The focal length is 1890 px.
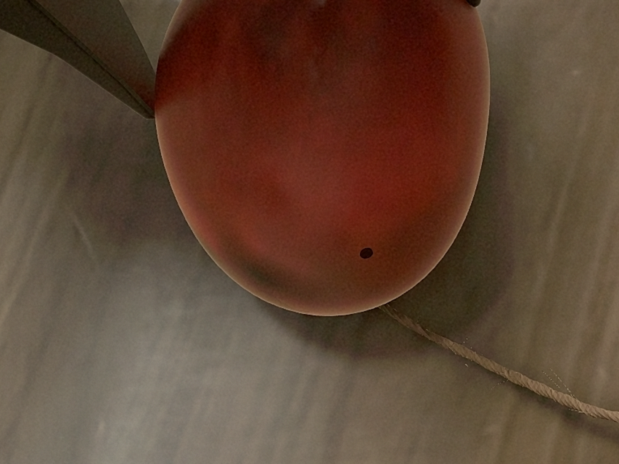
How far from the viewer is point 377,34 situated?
383 millimetres

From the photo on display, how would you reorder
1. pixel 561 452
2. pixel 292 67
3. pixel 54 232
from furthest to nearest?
pixel 54 232, pixel 561 452, pixel 292 67

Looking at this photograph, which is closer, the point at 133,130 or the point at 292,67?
the point at 292,67

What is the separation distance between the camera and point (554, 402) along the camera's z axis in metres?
0.42

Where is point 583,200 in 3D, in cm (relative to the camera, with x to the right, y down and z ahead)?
(6.4, -0.7, 44.3)

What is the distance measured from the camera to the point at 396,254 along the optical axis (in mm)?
392

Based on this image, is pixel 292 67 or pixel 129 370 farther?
pixel 129 370

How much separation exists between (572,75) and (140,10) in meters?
0.11

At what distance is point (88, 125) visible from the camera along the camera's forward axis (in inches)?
18.08

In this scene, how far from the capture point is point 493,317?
1.417 ft

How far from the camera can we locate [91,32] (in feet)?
1.31

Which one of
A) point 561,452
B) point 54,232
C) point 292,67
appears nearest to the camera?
point 292,67

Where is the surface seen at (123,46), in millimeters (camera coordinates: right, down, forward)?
(-41, -41, 417)

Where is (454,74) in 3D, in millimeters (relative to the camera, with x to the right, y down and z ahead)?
(30, -33, 392)

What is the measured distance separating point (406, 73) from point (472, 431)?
0.09 metres

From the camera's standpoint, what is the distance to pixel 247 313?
43.6 centimetres

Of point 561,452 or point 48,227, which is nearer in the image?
point 561,452

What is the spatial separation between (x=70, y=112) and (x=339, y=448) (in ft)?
0.36

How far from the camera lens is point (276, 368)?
42.9 centimetres

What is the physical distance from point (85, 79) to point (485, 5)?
0.10 metres

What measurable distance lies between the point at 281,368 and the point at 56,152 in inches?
3.11

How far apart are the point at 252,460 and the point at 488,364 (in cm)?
5.7

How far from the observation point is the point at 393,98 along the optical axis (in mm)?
382
